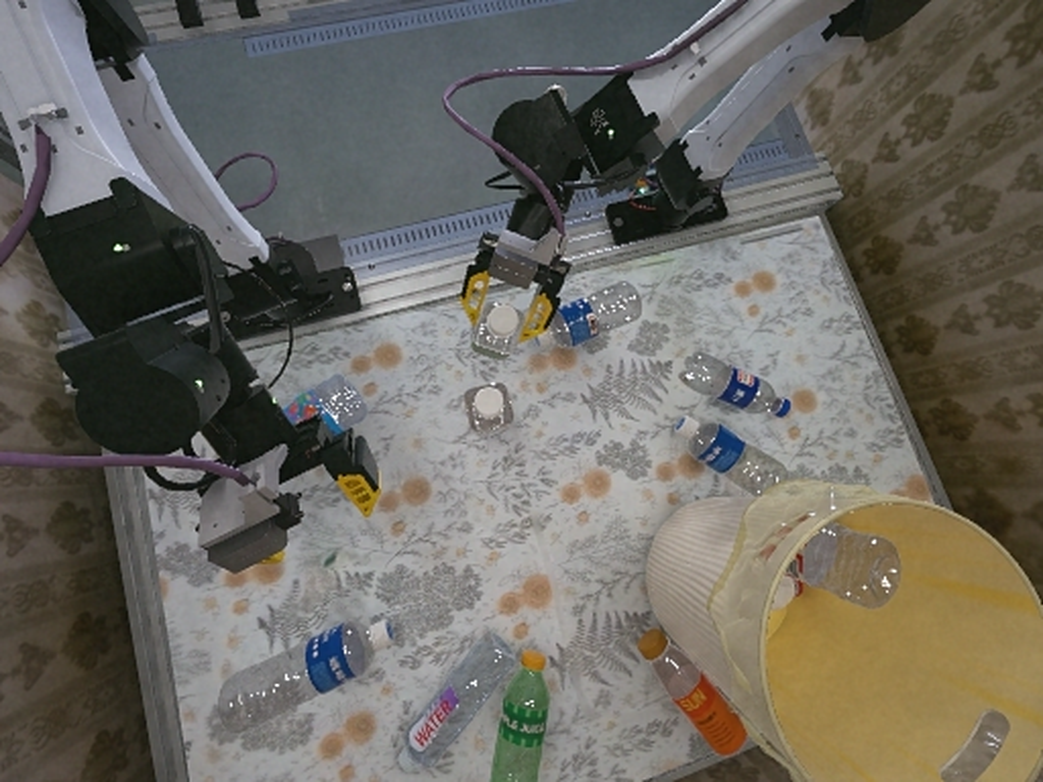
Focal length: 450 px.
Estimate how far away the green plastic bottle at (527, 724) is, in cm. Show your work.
Real size: about 5.7 cm
Endpoints: (499, 720), (545, 728)
Size in pixels = sqrt((545 - 499)^2 + (728 - 720)^2) = 47 px
Distance = focal length * real size / size in pixels = 450 * 5.7 / 47 = 54.6 cm
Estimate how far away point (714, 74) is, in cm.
39.9
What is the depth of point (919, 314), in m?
0.72
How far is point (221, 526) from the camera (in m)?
0.30
